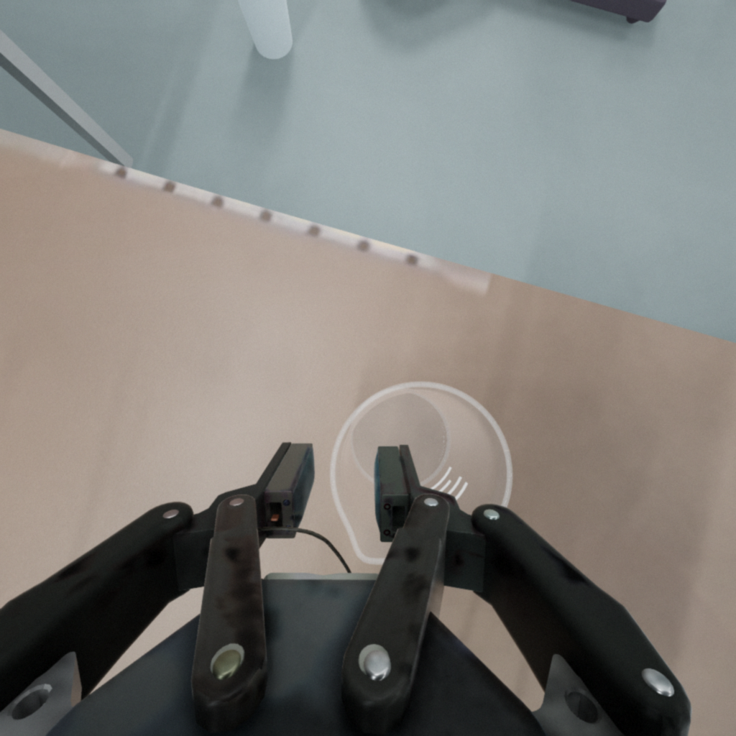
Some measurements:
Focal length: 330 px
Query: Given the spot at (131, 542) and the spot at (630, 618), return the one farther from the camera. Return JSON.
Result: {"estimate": "spot at (131, 542)"}
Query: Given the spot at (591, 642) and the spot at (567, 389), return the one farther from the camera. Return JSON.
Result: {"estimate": "spot at (567, 389)"}
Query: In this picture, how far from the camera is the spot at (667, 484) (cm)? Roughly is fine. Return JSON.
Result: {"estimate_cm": 24}
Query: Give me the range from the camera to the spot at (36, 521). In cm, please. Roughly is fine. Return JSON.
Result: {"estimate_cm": 24}
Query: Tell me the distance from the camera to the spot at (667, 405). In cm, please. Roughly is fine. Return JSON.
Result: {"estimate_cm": 25}
